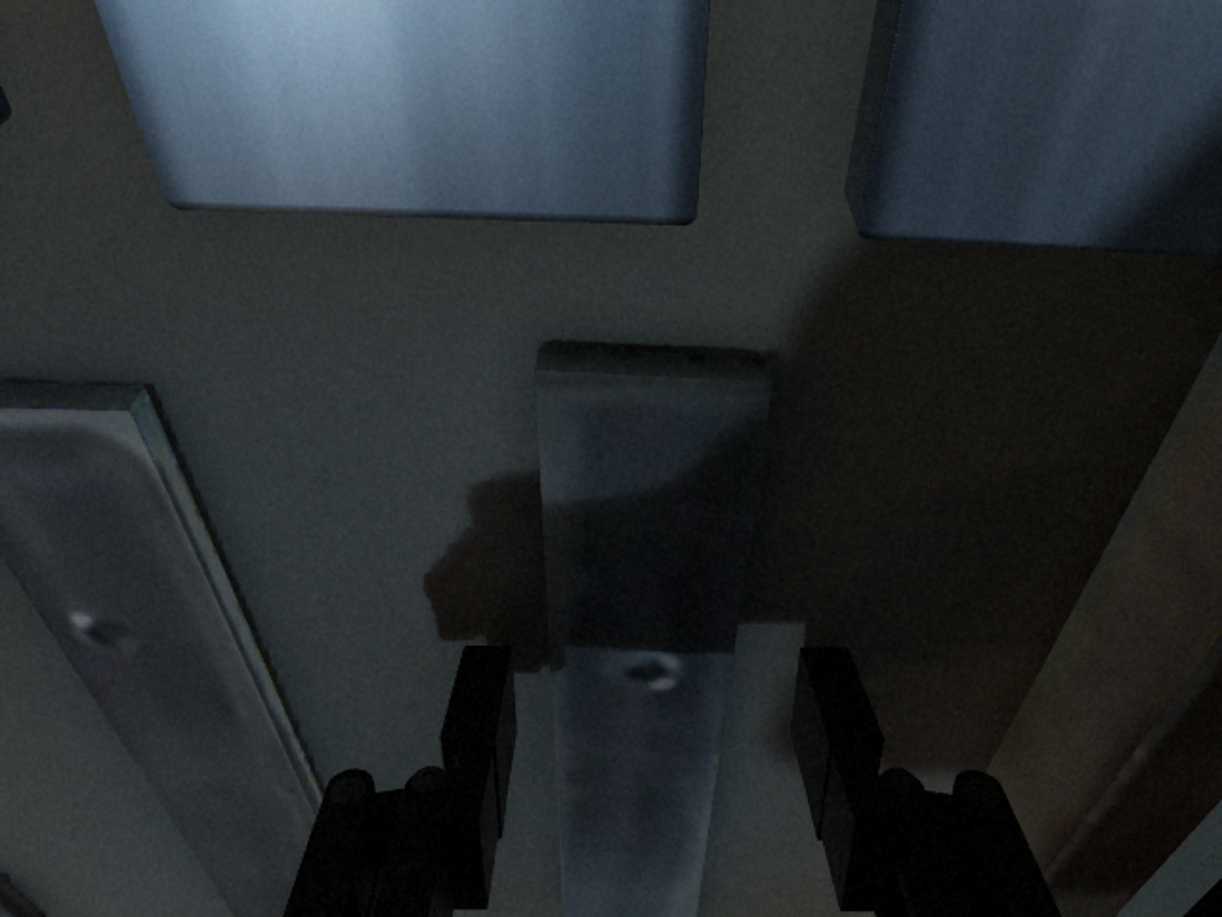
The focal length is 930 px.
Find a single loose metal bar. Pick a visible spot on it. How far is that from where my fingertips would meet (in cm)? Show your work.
Where the fingertips would meet: at (654, 705), depth: about 14.4 cm
Single loose metal bar: at (636, 581), depth: about 13.4 cm
Ahead = object depth - fingertip depth = 13.4 - 14.4 = -1.0 cm
Right of the fingertips: about -0.3 cm
Down from the fingertips: about -2.1 cm
Total distance = sqrt(ahead^2 + right^2 + down^2) = sqrt((-1.0)^2 + (-0.3)^2 + (-2.1)^2) = 2.3 cm
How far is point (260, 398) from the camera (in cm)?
11.9
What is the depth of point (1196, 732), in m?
0.131
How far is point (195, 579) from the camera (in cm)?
13.5
